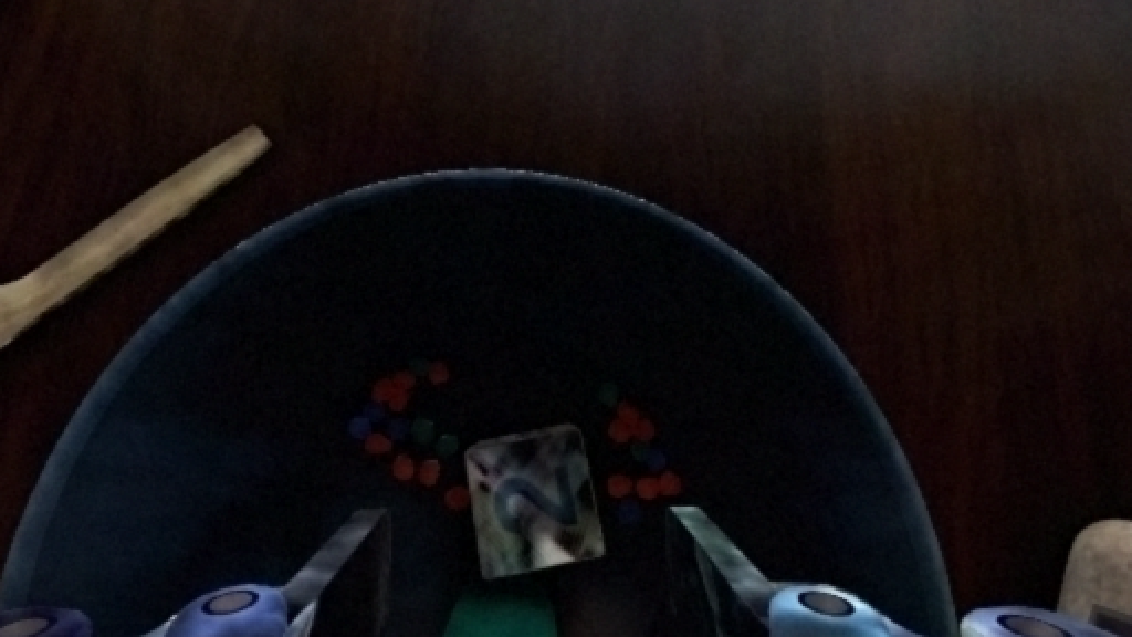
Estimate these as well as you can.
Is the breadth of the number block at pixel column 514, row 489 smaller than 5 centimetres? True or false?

True.

